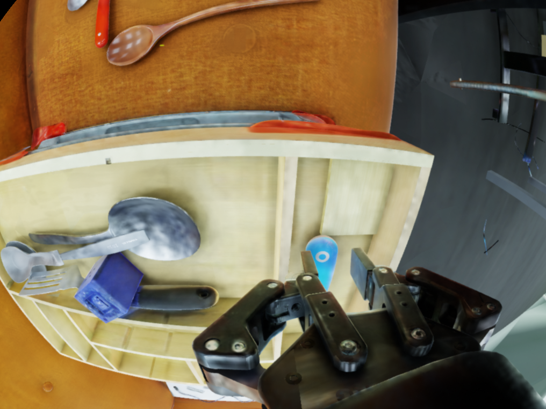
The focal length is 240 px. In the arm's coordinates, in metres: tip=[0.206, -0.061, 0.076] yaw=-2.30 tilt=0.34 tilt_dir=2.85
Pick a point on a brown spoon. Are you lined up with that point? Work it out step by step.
Brown spoon: pixel (127, 49)
Where the gripper would land: (327, 258)
Gap right in the picture ≈ -0.172 m
Gap up in the picture ≈ 0.190 m
Picture right, in the arm's axes = (cos(yaw), sin(yaw)) = (cos(-2.30), sin(-2.30)) = (-0.666, -0.746)
Picture up, in the arm's axes = (-sin(yaw), cos(yaw)) = (0.746, -0.666)
Move = gap right × picture right + gap up × picture up = -0.172 × (-0.666, -0.746) + 0.190 × (0.746, -0.666) = (0.256, 0.002) m
Goal = tip + move = (0.206, -0.061) + (0.256, 0.002) = (0.462, -0.059) m
Length of the move = √(0.256² + 0.002²) = 0.256 m
Lined up (within 0.02 m)? 0.256 ≥ 0.02, so no
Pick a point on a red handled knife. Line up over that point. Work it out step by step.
Red handled knife: pixel (99, 41)
Where the gripper would land: (327, 258)
Gap right in the picture ≈ -0.203 m
Gap up in the picture ≈ 0.209 m
Picture right, in the arm's axes = (cos(yaw), sin(yaw)) = (cos(-2.30), sin(-2.30)) = (-0.666, -0.746)
Picture up, in the arm's axes = (-sin(yaw), cos(yaw)) = (0.746, -0.666)
Move = gap right × picture right + gap up × picture up = -0.203 × (-0.666, -0.746) + 0.209 × (0.746, -0.666) = (0.291, 0.012) m
Goal = tip + move = (0.206, -0.061) + (0.291, 0.012) = (0.497, -0.049) m
Length of the move = √(0.291² + 0.012²) = 0.291 m
Lined up before the move (within 0.02 m)? 0.291 ≥ 0.02, so no
